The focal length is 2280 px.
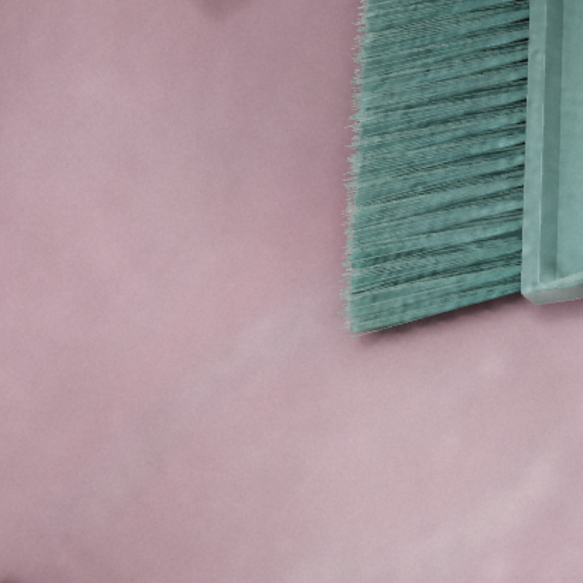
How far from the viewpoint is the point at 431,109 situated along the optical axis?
687mm

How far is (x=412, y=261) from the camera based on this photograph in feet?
2.201

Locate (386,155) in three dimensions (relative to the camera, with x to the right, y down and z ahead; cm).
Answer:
(2.8, -4.1, 68.9)

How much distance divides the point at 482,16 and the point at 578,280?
0.100 meters

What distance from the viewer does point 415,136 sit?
686mm

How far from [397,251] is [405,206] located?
15 millimetres

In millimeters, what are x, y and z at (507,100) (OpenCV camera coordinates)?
(63, -56, 671)

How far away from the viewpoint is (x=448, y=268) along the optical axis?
0.663 m

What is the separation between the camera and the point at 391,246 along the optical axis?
2.220ft

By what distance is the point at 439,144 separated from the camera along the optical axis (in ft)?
2.243

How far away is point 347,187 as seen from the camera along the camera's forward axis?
695 millimetres

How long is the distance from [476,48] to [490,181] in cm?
4.4

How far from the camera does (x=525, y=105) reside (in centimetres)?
67.6

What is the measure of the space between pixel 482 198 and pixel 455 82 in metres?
0.038

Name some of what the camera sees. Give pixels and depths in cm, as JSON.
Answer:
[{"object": "green brush", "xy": [445, 237], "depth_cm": 66.7}]
